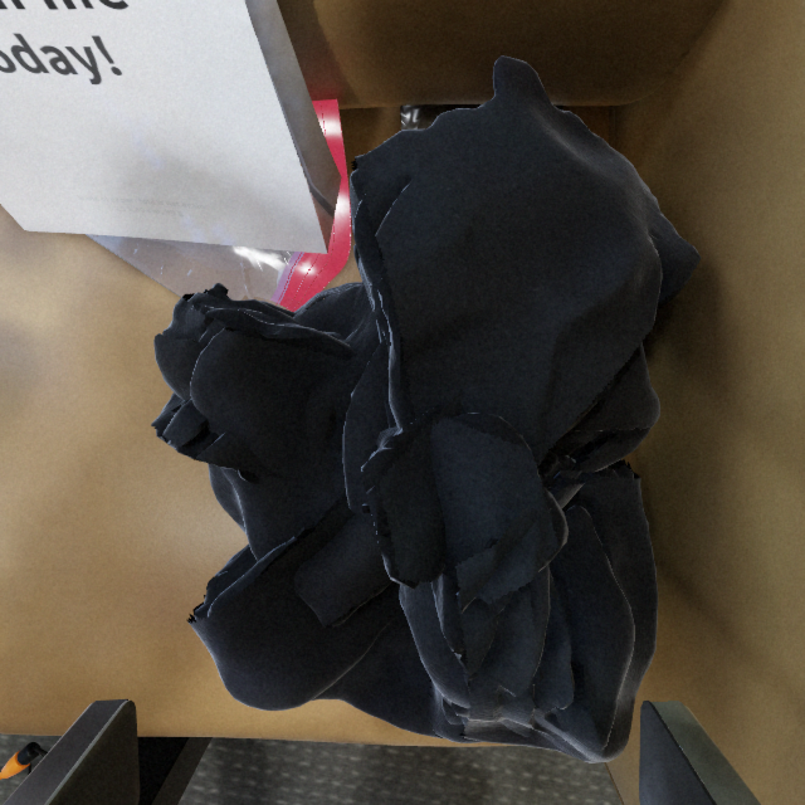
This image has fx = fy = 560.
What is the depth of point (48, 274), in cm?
40.9
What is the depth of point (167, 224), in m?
0.38
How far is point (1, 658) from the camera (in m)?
0.43
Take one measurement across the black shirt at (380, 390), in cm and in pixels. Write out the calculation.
Real size ≈ 24.6 cm
Edge pixels: (158, 365), (656, 421)
Size in pixels = √((656 − 158)² + (421 − 365)²) = 501 px
